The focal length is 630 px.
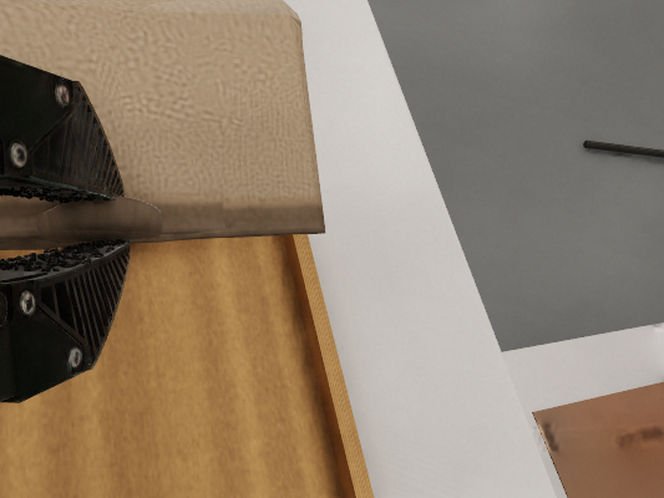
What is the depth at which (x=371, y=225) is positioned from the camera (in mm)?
373

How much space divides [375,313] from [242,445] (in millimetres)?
104

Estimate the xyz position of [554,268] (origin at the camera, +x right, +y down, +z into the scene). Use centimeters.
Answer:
(50.8, 4.4, 144.1)

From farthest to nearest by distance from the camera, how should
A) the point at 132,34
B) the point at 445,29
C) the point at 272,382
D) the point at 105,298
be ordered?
the point at 445,29
the point at 272,382
the point at 132,34
the point at 105,298

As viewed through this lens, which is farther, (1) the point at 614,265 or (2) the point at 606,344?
(1) the point at 614,265

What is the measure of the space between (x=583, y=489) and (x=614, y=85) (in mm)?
1192

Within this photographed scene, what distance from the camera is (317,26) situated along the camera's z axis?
1.454 feet

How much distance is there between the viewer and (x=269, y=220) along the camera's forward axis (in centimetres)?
22.5

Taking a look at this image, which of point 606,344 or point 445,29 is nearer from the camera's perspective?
point 606,344

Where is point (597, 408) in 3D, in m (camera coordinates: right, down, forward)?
(0.538, 0.325, 1.282)

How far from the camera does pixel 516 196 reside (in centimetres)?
152.0

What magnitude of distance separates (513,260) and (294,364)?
1.19 m

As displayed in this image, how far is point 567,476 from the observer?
3.910 feet

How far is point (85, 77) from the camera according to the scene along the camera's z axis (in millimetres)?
209

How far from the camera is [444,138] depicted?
154.9cm

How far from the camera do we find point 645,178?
1678 mm

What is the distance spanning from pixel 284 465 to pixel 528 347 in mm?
1120
